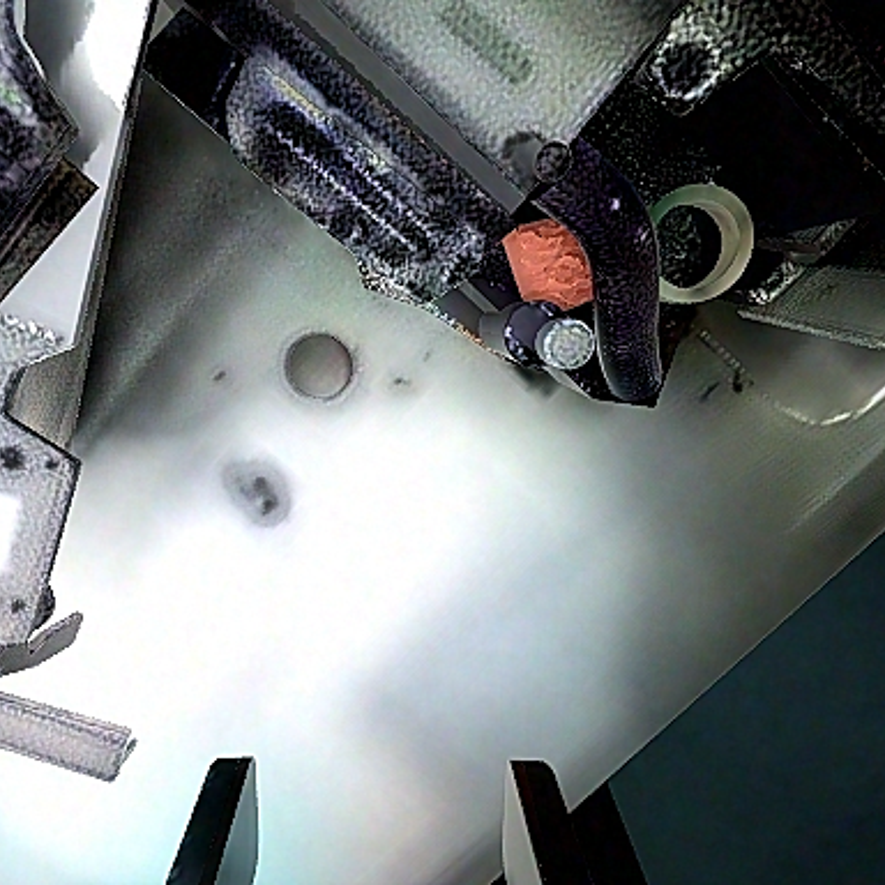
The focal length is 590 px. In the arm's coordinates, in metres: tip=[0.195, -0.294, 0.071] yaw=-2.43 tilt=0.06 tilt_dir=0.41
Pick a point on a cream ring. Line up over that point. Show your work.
Cream ring: pixel (729, 203)
Going straight down, the gripper lands at: (405, 503)
Offset right in the image ≈ 0.093 m
Offset up in the image ≈ 0.110 m
Image right, in the arm's axes = (cos(yaw), sin(yaw)) = (cos(-2.43), sin(-2.43)) = (-0.757, -0.653)
Image up, in the arm's axes = (-sin(yaw), cos(yaw)) = (0.653, -0.757)
Move = offset right × image right + offset up × image up = 0.093 × (-0.757, -0.653) + 0.110 × (0.653, -0.757) = (0.001, -0.144) m
Target = tip + move = (0.195, -0.294) + (0.001, -0.144) = (0.196, -0.438) m
Distance to move = √(0.001² + (-0.144)²) = 0.144 m
Lined up before the move (within 0.02 m)? 0.144 ≥ 0.02, so no
